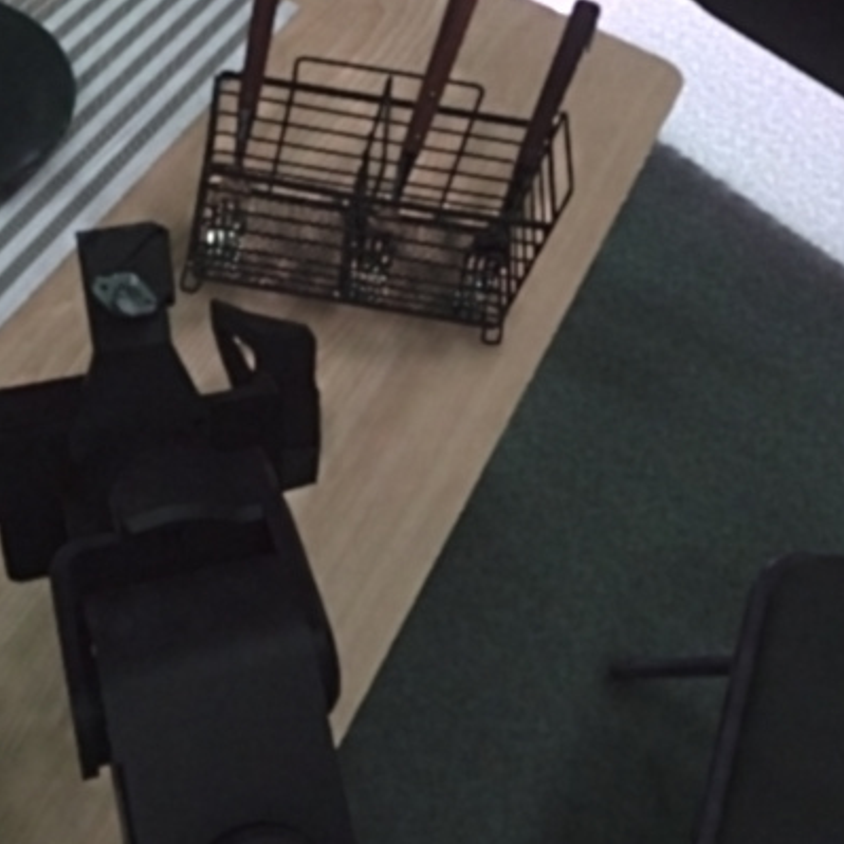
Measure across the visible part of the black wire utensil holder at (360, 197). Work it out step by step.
True span: about 19.7 cm
Edge pixels: (201, 165), (554, 226)
Apparent span = sqrt((554 - 201)^2 + (226 - 165)^2) = 358 px
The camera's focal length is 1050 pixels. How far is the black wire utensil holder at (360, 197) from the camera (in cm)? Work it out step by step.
Distance from the camera = focal length * true span / apparent span = 1050 * 19.7 / 358 = 57.8 cm
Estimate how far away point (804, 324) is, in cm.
154.2
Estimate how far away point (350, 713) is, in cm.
54.1
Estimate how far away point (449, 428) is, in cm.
64.8
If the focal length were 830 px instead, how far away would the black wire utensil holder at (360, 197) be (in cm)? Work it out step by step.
Distance from the camera = focal length * true span / apparent span = 830 * 19.7 / 358 = 45.7 cm
